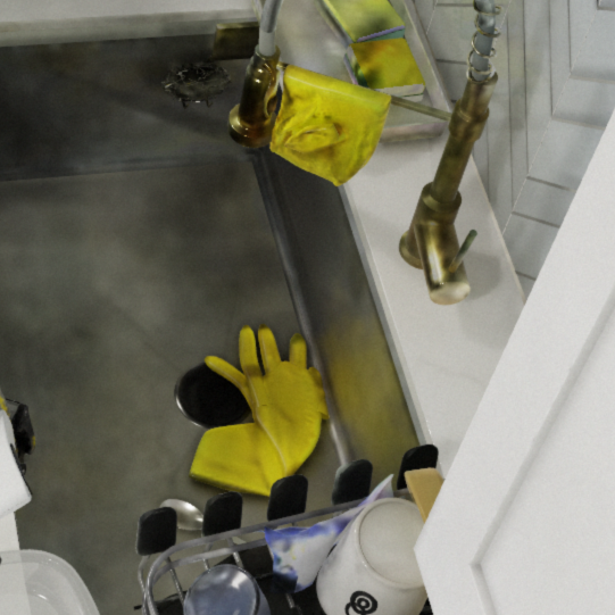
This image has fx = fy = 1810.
Guess how far the yellow rubber glove @ <264, 458> is from the lens. In centimeters, please. No need to be exact. Just the number.
Answer: 196
Guess how far the gold faucet @ <440, 208> is from the lens. In centimeters, please. No need to be exact. Just the number.
Answer: 180
Guess how far the plastic bag @ <302, 570> is from the lens. In centimeters, please. No need to be exact. Just the number.
Answer: 153
